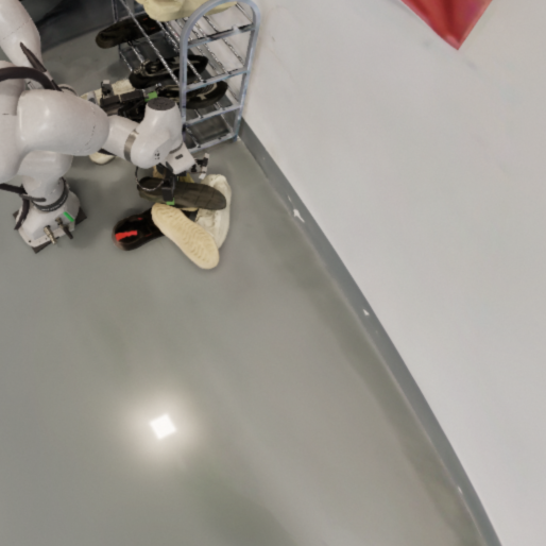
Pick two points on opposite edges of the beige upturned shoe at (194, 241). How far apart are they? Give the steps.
True size ≈ 26.0 cm
Endpoints: (155, 203), (217, 263)
Size in the image = √((217 - 155)² + (263 - 203)²) = 86 px
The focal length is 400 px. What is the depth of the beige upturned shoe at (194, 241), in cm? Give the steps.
Depth = focal length · true size / size in the image = 400 · 26.0 / 86 = 120.9 cm
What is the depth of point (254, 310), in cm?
116.2
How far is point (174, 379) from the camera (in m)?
1.07
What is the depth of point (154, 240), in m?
1.22
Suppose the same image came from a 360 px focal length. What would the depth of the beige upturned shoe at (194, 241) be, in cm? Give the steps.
Depth = focal length · true size / size in the image = 360 · 26.0 / 86 = 108.8 cm
